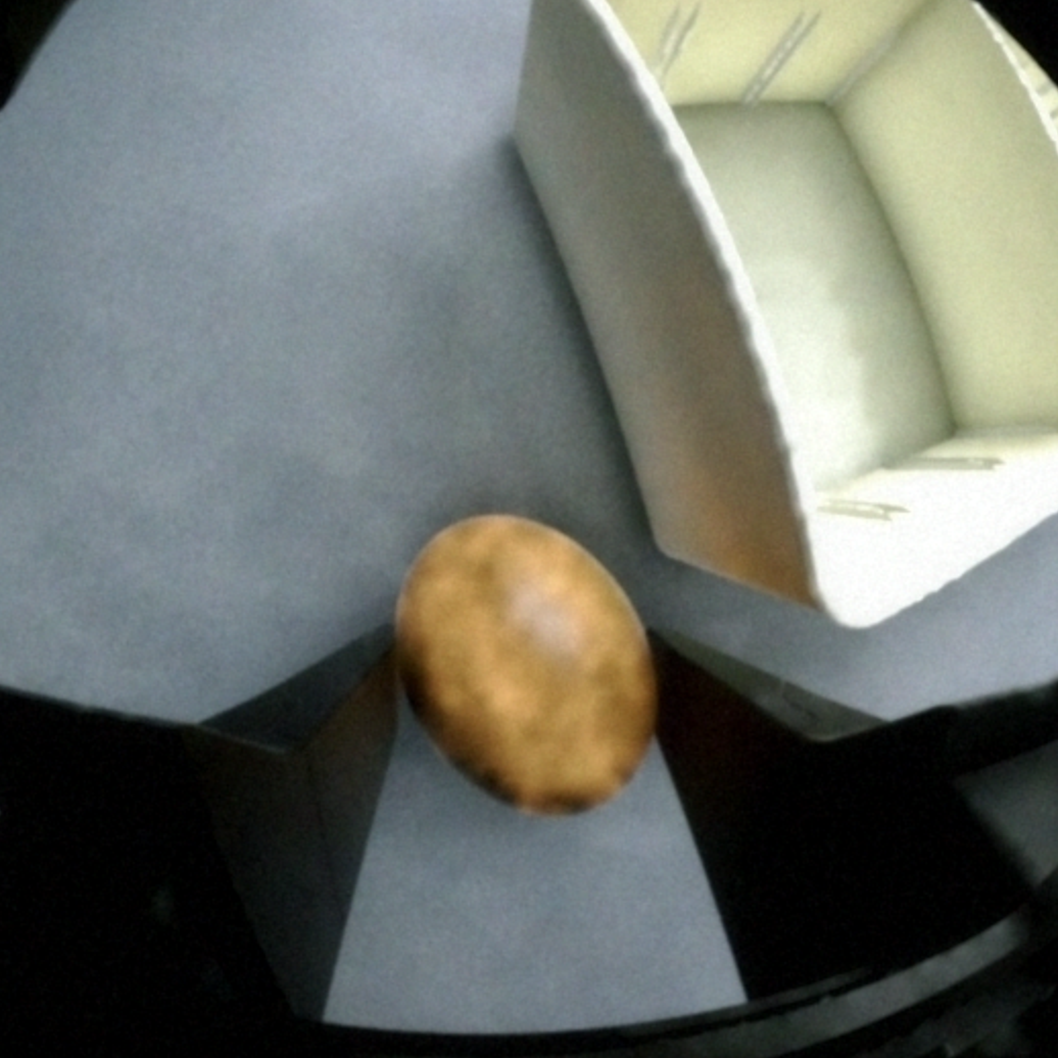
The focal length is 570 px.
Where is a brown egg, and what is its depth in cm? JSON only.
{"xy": [554, 662], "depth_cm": 7.9}
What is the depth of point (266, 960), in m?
0.04
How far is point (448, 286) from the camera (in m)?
0.12
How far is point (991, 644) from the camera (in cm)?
13.6
